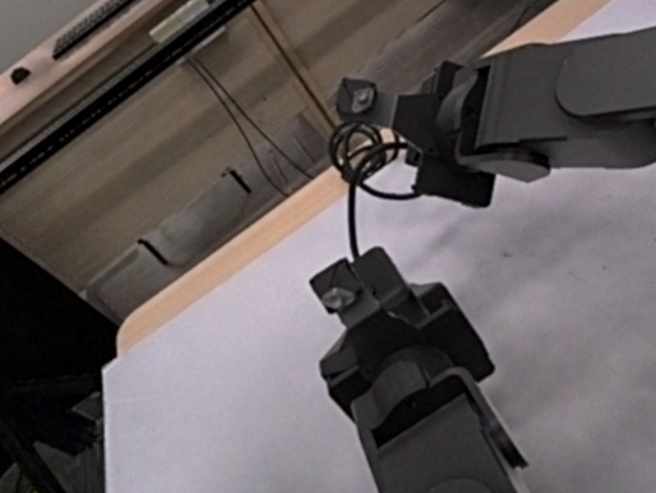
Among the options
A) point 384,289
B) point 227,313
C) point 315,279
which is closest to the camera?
point 315,279

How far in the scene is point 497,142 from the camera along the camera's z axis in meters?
0.321

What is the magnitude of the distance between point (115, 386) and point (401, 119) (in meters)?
0.491

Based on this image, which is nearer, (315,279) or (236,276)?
(315,279)

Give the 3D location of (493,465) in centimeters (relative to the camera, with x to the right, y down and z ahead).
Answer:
(7.6, 10.1, 24.3)

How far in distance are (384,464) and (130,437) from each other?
41.9cm

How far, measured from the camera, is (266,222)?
771 millimetres

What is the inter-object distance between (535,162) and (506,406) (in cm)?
19.5

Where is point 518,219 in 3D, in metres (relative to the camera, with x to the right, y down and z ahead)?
(0.184, -0.025, 0.513)

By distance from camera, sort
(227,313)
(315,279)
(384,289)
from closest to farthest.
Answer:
(315,279) → (384,289) → (227,313)

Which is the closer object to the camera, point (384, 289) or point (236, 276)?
point (384, 289)

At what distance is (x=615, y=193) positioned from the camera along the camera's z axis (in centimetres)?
47.2

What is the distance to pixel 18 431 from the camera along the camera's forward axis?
4.815 ft

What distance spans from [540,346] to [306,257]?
30.1 cm

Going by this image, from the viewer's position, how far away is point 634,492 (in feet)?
1.083

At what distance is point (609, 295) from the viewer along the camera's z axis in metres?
0.418

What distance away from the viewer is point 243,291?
26.24 inches

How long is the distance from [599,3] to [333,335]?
0.546 m

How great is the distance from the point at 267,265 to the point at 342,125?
19.4cm

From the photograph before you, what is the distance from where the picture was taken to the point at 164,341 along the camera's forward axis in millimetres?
686

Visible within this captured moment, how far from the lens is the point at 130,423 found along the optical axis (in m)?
0.624

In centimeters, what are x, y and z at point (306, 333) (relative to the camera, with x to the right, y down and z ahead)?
(-2.0, 9.2, 56.7)

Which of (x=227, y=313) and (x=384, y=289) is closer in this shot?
(x=384, y=289)
